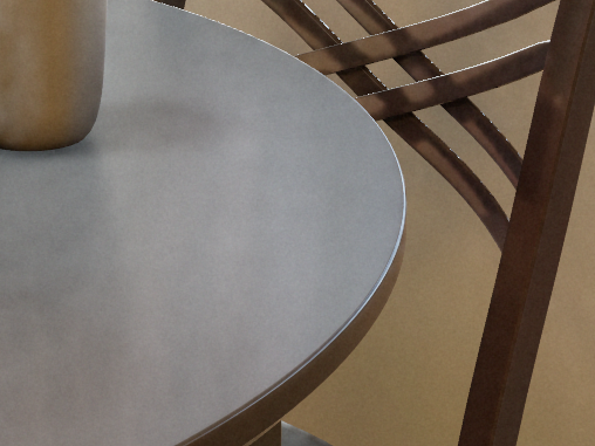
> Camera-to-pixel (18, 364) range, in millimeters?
Approximately 940 millimetres.
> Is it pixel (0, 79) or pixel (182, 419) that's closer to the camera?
Pixel (182, 419).
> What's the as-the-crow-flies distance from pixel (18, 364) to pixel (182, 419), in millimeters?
Straight line: 89 millimetres.
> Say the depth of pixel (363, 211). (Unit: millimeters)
About 1127 millimetres.
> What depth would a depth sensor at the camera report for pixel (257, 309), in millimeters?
The depth is 1002 millimetres.
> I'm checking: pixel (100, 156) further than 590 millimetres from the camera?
Yes
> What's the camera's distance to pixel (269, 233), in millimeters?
Roughly 1094 millimetres.
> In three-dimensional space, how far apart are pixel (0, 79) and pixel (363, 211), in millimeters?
About 214 millimetres, straight-line.
